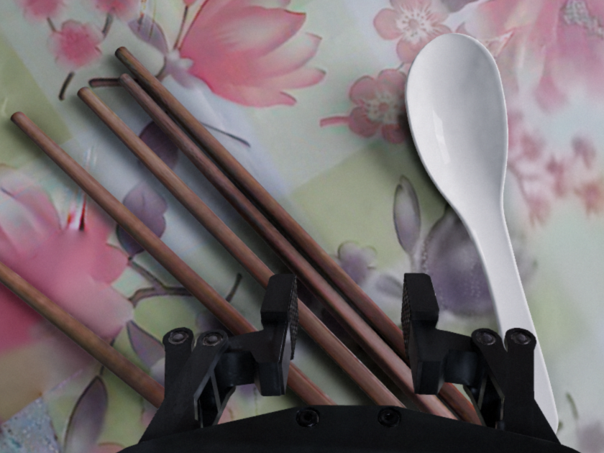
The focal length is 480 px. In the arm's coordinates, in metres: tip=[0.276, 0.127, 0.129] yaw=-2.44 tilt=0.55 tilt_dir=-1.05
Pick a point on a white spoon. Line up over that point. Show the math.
White spoon: at (472, 135)
Where the gripper would land: (337, 289)
Gap right in the image ≈ 0.053 m
Gap up in the image ≈ 0.061 m
Image right, in the arm's axes = (cos(yaw), sin(yaw)) = (cos(-2.44), sin(-2.44)) = (-0.764, -0.645)
Image up, in the arm's axes = (-sin(yaw), cos(yaw)) = (0.645, -0.764)
Move = gap right · image right + gap up · image up = 0.053 · (-0.764, -0.645) + 0.061 · (0.645, -0.764) = (-0.001, -0.081) m
Target = tip + move = (0.276, 0.127) + (-0.001, -0.081) = (0.275, 0.046) m
Distance to move = √((-0.001)² + (-0.081)²) = 0.081 m
Lined up before the move (within 0.02 m)? 0.081 ≥ 0.02, so no
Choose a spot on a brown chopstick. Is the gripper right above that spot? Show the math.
Brown chopstick: at (262, 197)
Where the gripper would land: (337, 289)
Gap right in the image ≈ -0.029 m
Gap up in the image ≈ 0.036 m
Image right, in the arm's axes = (cos(yaw), sin(yaw)) = (cos(-2.44), sin(-2.44)) = (-0.764, -0.645)
Image up, in the arm's axes = (-sin(yaw), cos(yaw)) = (0.645, -0.764)
Move = gap right · image right + gap up · image up = -0.029 · (-0.764, -0.645) + 0.036 · (0.645, -0.764) = (0.045, -0.009) m
Target = tip + move = (0.276, 0.127) + (0.045, -0.009) = (0.321, 0.118) m
Distance to move = √(0.045² + (-0.009)²) = 0.046 m
Lined up (within 0.02 m)? 0.046 ≥ 0.02, so no
